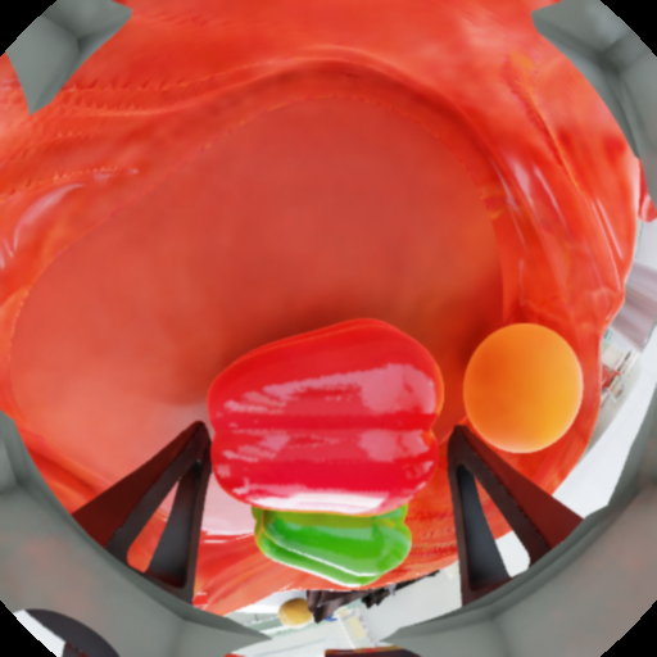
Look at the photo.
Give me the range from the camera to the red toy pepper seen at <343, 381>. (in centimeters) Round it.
7 centimeters
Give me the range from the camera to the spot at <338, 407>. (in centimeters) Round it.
7 centimeters
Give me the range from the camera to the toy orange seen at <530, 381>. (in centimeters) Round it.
11 centimeters
